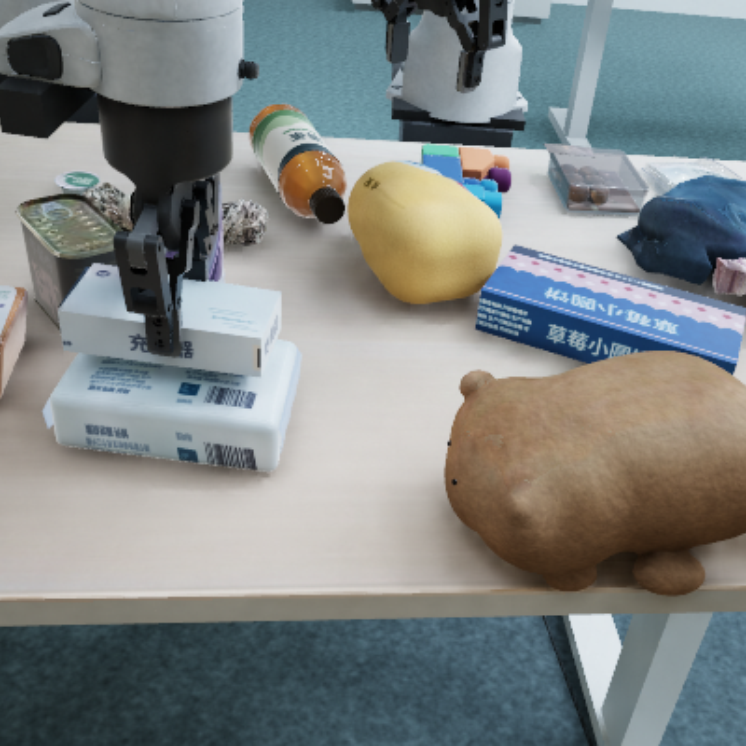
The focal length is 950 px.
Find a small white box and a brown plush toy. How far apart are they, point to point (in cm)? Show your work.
Small white box: at (213, 342), depth ≈ 61.0 cm
Brown plush toy: at (717, 470), depth ≈ 55.2 cm
Difference in the image plane ≈ 31.7 cm
Depth difference = 61.0 - 55.2 = 5.8 cm
Distance = sqrt(difference in the image plane^2 + depth difference^2) = sqrt(31.7^2 + 5.8^2) = 32.2 cm
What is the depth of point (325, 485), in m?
0.64
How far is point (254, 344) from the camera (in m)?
0.61
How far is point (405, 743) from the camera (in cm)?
131.0
